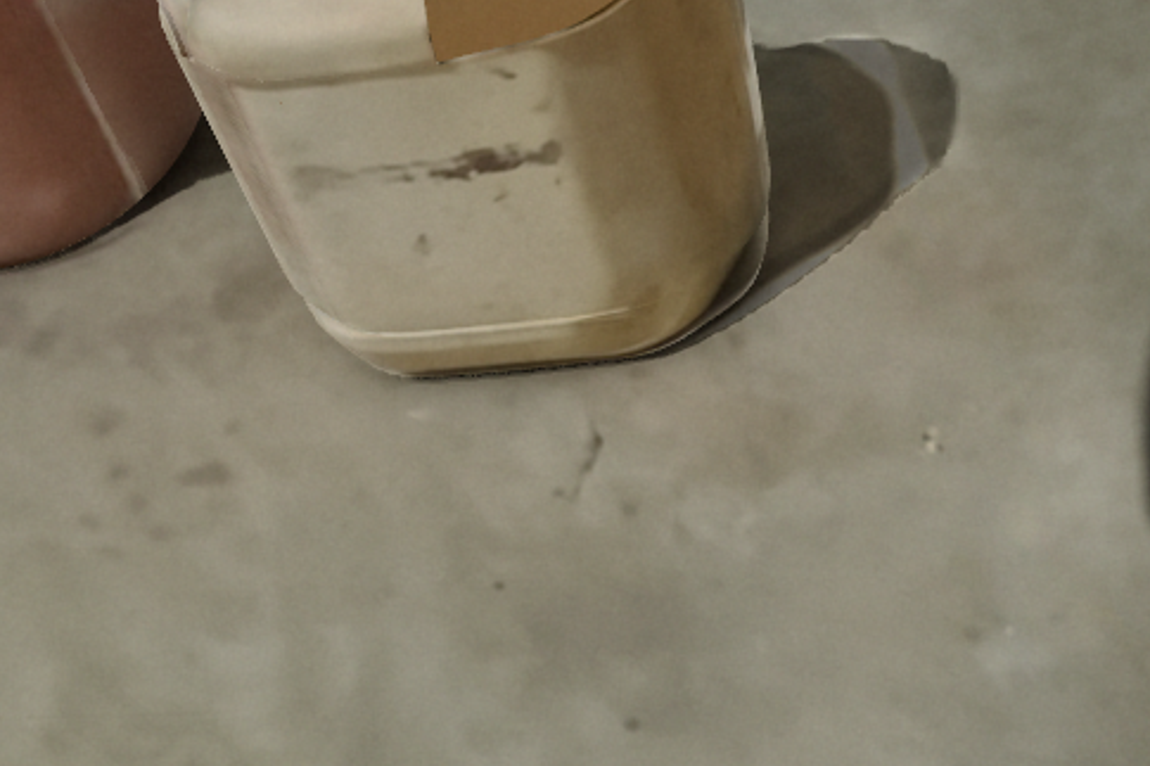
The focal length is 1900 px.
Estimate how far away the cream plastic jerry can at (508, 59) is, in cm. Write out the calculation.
Actual size: about 23.1 cm
Opposite edges: (199, 101), (749, 28)
Size in the image = sqrt((749 - 199)^2 + (101 - 28)^2) = 555 px
Distance = focal length * actual size / size in the image = 1900 * 23.1 / 555 = 79.1 cm
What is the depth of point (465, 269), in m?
0.86
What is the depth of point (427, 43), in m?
0.74
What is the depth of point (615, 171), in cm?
80.3
